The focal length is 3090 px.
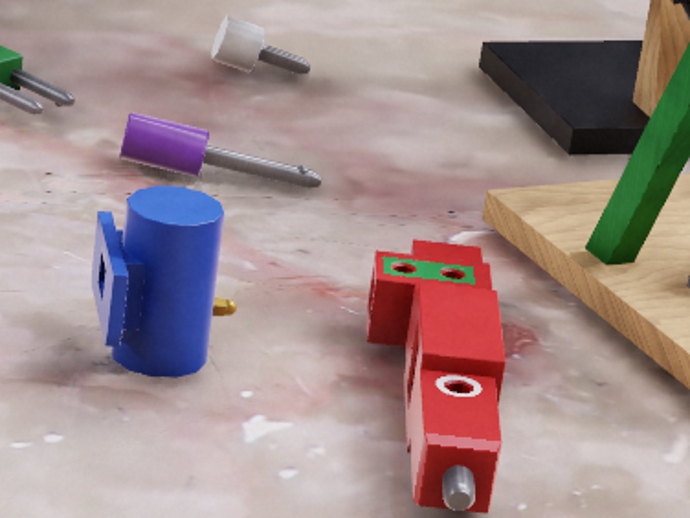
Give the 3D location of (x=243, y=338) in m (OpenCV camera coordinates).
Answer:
(-0.029, 0.023, 0.874)

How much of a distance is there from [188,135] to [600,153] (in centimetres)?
15.0

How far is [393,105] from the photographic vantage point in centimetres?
105.7

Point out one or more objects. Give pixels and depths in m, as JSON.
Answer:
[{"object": "white pin", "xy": [244, 48], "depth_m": 1.058}, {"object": "purple bolt", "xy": [151, 138], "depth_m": 0.967}, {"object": "headstock", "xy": [461, 359], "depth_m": 0.810}, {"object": "bearing", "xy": [162, 247], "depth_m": 0.827}]

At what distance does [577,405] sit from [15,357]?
0.157 m

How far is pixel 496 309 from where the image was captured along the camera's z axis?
84.0cm

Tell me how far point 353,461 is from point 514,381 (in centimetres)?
7.6

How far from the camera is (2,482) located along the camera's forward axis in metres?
0.779

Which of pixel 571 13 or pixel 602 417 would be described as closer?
pixel 602 417

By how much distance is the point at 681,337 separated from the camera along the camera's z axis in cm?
88.3

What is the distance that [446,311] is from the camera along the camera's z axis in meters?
0.834

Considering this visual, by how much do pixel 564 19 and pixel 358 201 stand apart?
0.215m

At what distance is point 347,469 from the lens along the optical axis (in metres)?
0.810

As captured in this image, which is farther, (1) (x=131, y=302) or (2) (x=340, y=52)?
(2) (x=340, y=52)

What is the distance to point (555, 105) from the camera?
1.044 meters

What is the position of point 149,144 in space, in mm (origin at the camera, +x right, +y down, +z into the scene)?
(-61, -36, 967)

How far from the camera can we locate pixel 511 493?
809mm

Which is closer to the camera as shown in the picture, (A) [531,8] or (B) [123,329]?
(B) [123,329]
